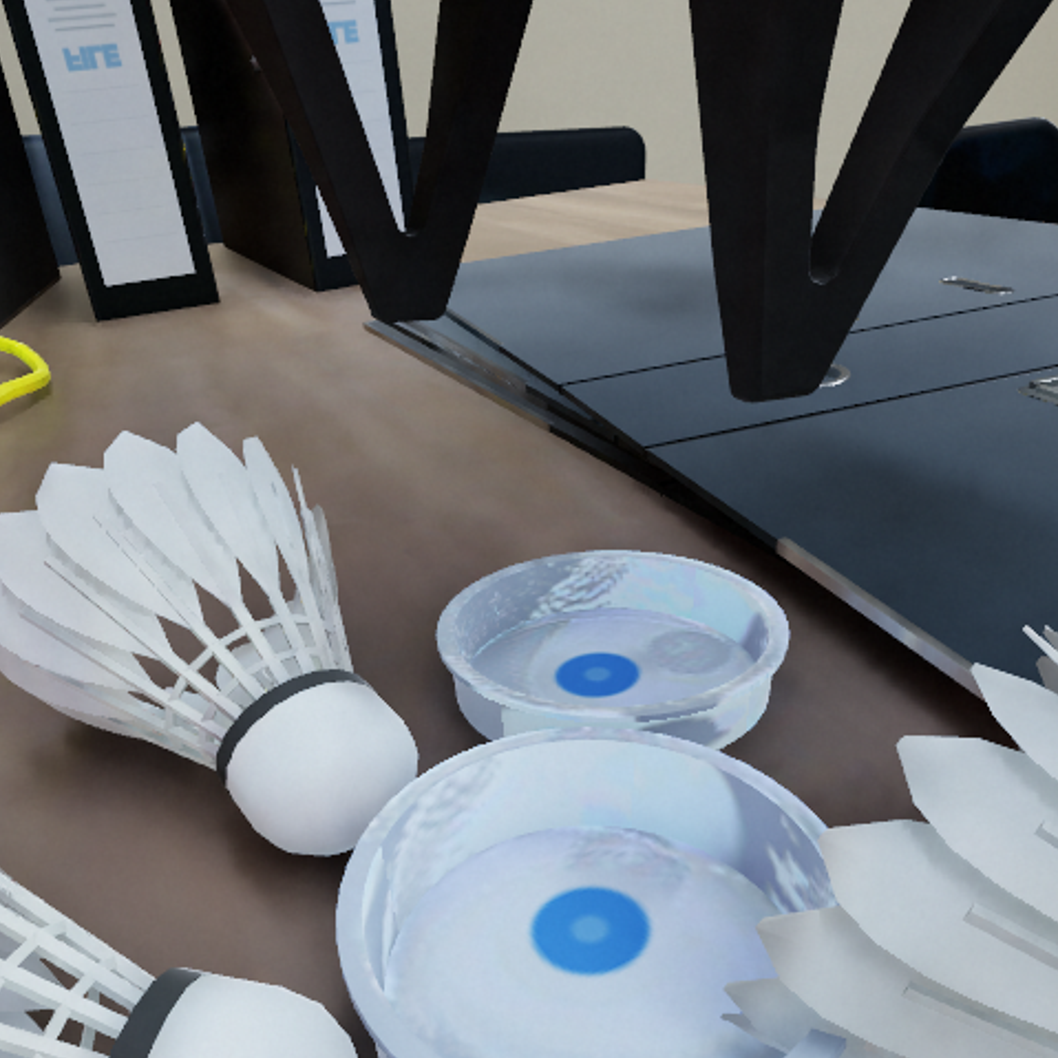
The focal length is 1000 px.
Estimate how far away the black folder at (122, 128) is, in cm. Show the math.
Actual size ~ 7.0 cm
Opposite edges: (44, 147), (176, 116)
Size in pixels = sqrt((176 - 44)**2 + (147 - 116)**2) = 136 px
Distance from the camera = focal length * actual size / size in pixels = 1000 * 7.0 / 136 = 51.5 cm
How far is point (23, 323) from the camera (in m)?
0.59
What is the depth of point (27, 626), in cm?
16.6
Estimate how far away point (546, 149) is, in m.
1.52
